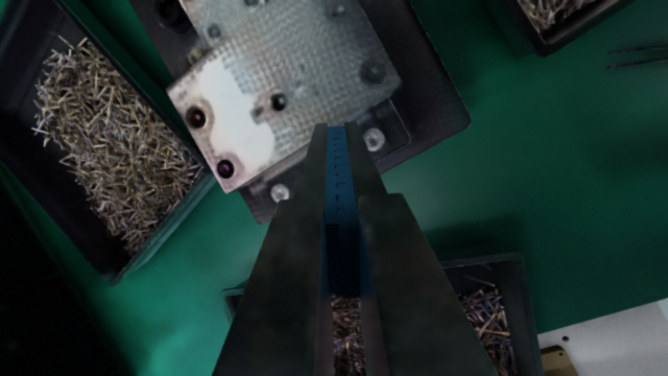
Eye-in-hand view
Say the depth of point (223, 232). (in millimetres) Number only. 280
Under 280 millimetres from the camera, point (573, 80)? Answer yes or no. yes
Tell me the distance from the viewpoint to point (628, 83). (in millimetres) Number only. 185
